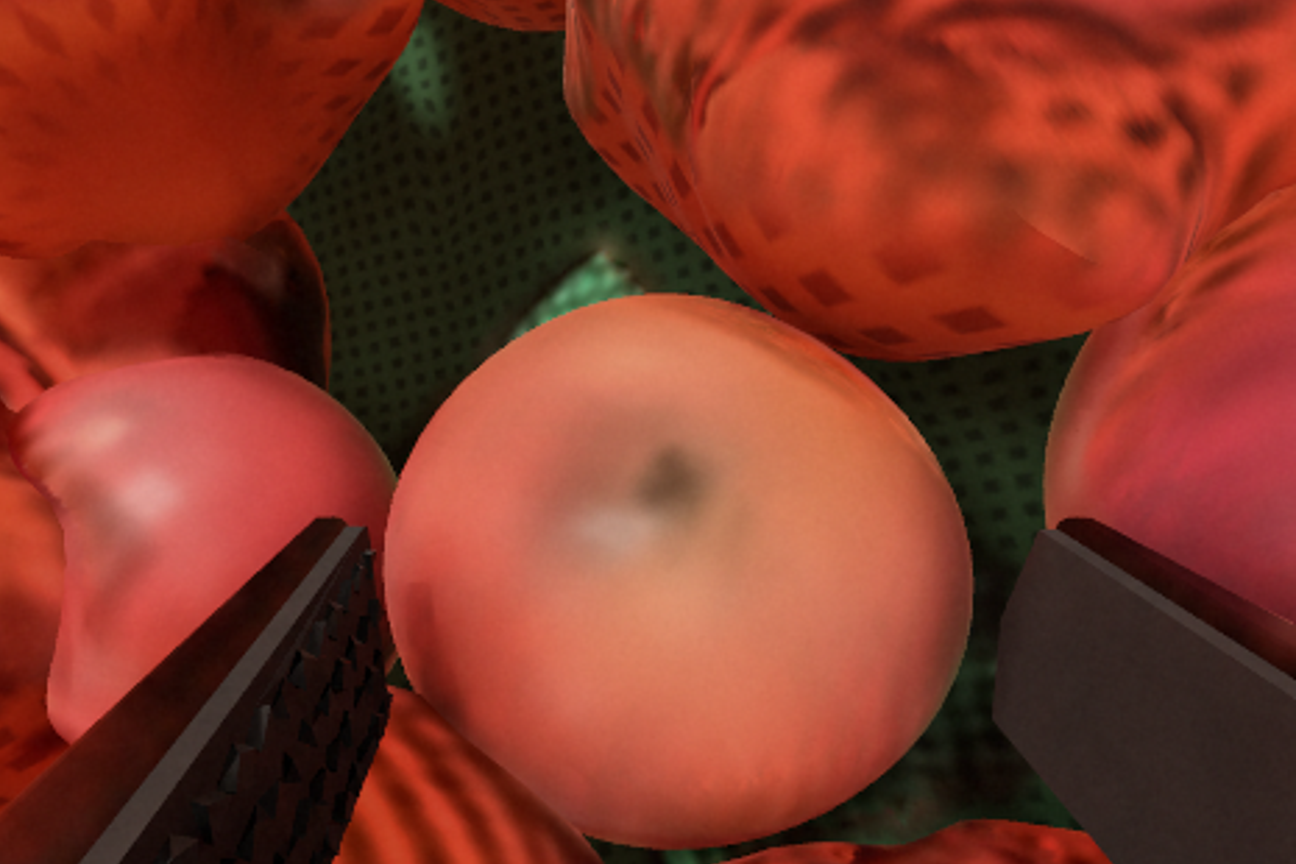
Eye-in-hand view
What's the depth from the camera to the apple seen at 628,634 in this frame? 0.080 m
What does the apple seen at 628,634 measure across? 0.074 m
